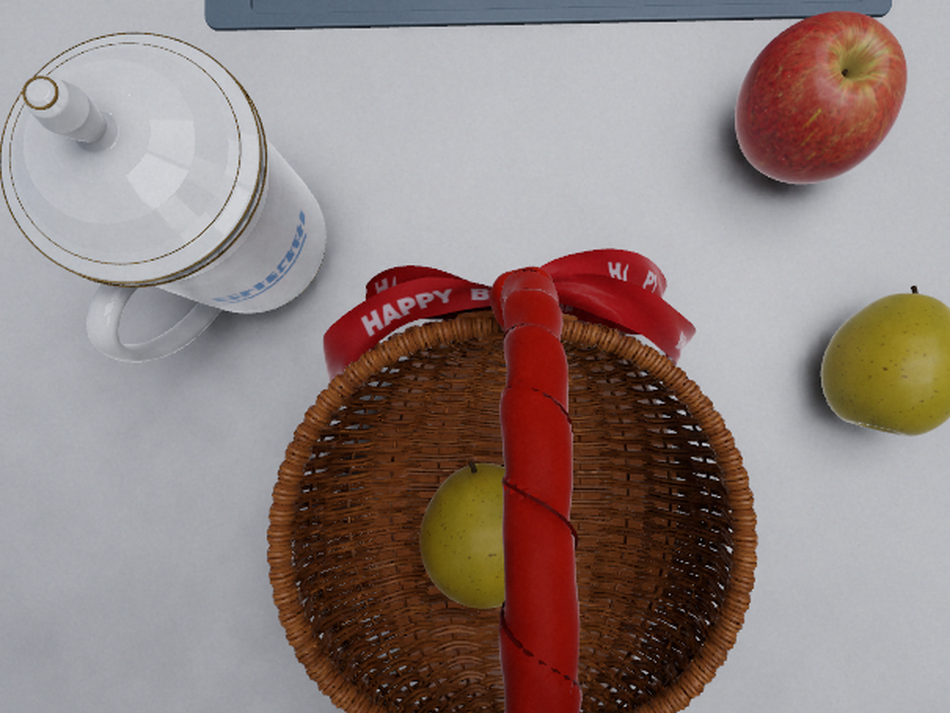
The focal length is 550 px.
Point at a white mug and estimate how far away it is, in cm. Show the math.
Location: (275, 245)
Edges: (138, 362), (286, 162)
Span in the image = √((286 − 138)² + (362 − 162)²) = 249 px
True span ≈ 10.2 cm
Depth = focal length × true span ÷ span in the image = 550 × 10.2 ÷ 249 = 22.5 cm
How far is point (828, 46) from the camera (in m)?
0.231
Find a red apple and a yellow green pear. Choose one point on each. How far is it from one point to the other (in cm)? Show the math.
Red apple: at (834, 126), depth ≈ 23.6 cm
Yellow green pear: at (894, 365), depth ≈ 24.1 cm
Offset across the image ≈ 10.7 cm
Depth offset = 24.1 − 23.6 = 0.5 cm
Total distance = √(offset across the image² + depth offset²) = √(10.7² + 0.5²) = 10.7 cm
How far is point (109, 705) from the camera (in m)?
0.275
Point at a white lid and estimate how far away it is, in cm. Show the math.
Location: (76, 179)
Edges: (12, 216), (247, 99)
Span in the image = √((247 − 12)² + (216 − 99)²) = 263 px
True span ≈ 9.0 cm
Depth = focal length × true span ÷ span in the image = 550 × 9.0 ÷ 263 = 18.8 cm
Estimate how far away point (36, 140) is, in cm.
17.8
